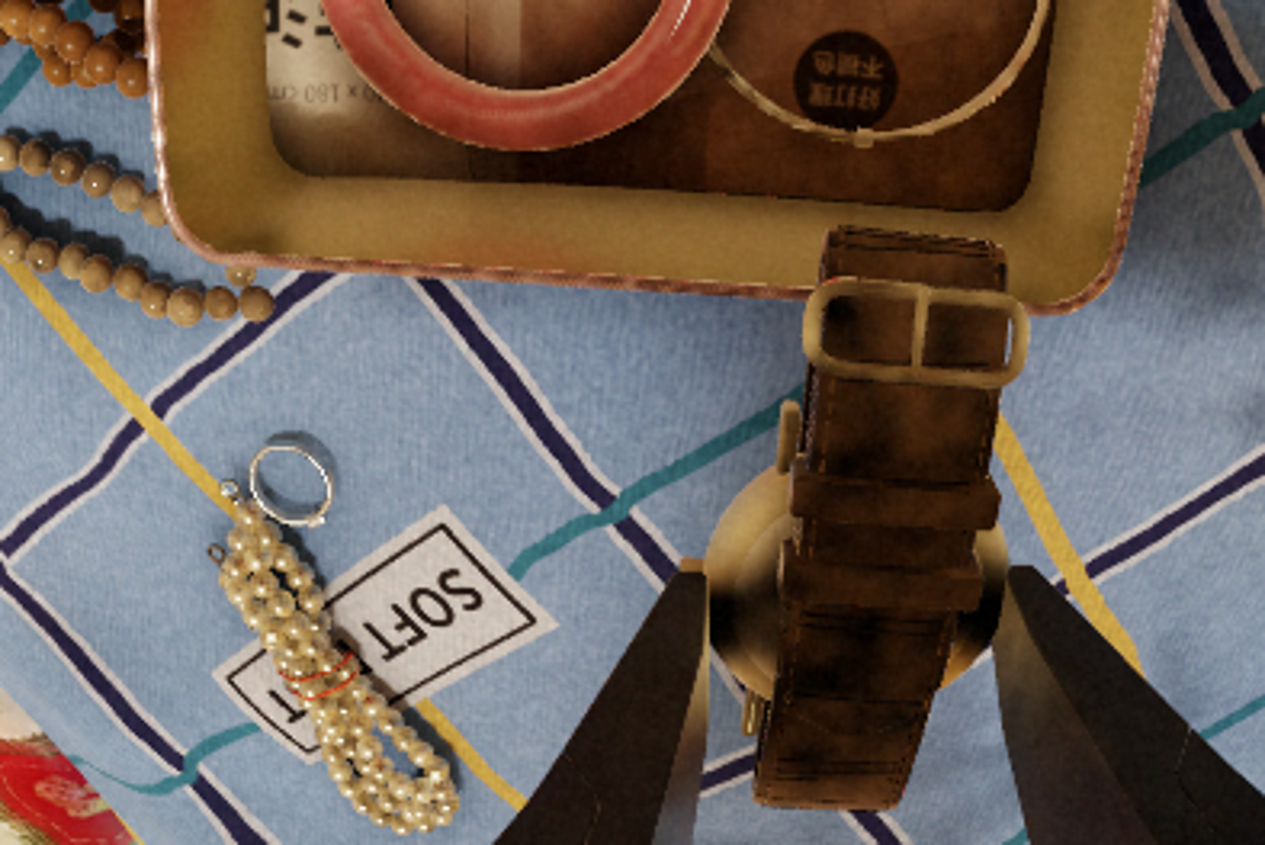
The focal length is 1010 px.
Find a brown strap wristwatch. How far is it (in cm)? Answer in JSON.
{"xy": [836, 647], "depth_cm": 10.4}
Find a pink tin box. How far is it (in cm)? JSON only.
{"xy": [1054, 239], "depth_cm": 17.3}
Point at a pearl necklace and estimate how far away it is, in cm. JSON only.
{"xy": [303, 650], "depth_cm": 22.5}
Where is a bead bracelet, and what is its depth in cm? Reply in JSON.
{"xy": [136, 277], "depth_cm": 19.3}
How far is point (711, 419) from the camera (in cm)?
21.4
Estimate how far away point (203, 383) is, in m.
0.21
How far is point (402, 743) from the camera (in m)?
0.24
